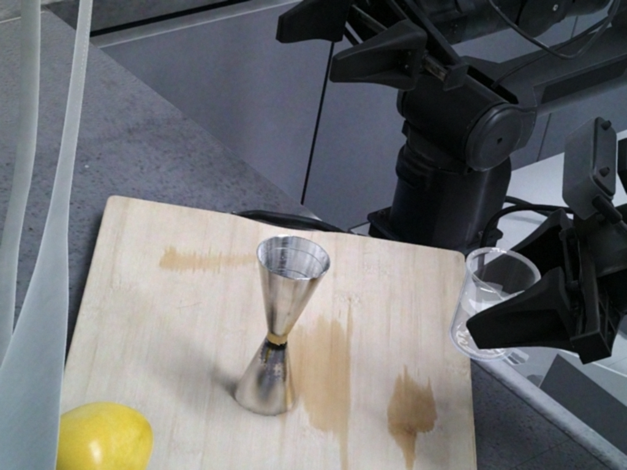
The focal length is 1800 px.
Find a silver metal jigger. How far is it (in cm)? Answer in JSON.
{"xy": [288, 284], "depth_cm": 111.6}
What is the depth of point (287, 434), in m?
1.165
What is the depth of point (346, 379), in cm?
122.3
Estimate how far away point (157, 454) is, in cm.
112.7
